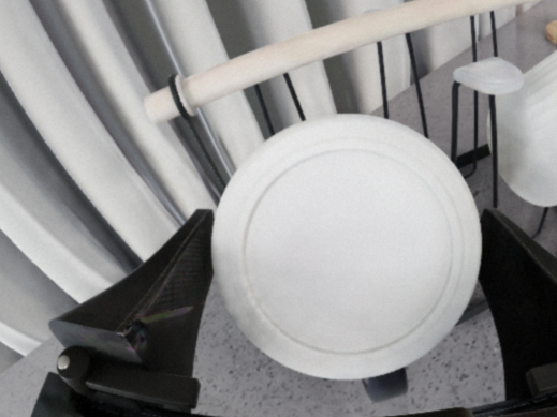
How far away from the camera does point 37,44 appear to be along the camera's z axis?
17.9cm

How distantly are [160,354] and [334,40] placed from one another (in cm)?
12.6

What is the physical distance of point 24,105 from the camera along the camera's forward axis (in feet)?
0.70

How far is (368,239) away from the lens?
0.336 feet

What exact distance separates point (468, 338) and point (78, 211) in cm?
36.7

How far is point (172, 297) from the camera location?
9.5 cm

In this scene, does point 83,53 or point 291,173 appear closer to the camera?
point 291,173

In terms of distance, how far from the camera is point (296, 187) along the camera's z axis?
105 millimetres

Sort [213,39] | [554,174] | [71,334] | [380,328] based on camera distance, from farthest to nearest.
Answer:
[213,39] → [554,174] → [380,328] → [71,334]

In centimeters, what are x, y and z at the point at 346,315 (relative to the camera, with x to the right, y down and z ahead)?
(2.0, 3.3, 10.5)

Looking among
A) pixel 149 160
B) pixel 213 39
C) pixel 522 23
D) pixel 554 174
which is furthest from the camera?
pixel 522 23

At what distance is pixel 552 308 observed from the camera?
2.86 inches

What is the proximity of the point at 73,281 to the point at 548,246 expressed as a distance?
39.5 cm

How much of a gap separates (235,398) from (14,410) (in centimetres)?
25.1

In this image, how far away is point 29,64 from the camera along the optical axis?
0.18 metres

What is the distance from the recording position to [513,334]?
0.09m

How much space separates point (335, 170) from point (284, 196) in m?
0.02

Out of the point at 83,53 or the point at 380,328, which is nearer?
the point at 380,328

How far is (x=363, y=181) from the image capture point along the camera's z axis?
102 millimetres

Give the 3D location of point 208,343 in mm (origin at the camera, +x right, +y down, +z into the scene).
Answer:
(-54, 102, 254)

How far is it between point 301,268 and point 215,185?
332 millimetres

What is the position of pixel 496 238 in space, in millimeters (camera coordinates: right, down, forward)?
(74, 12, 106)

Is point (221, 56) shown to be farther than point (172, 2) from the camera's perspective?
Yes
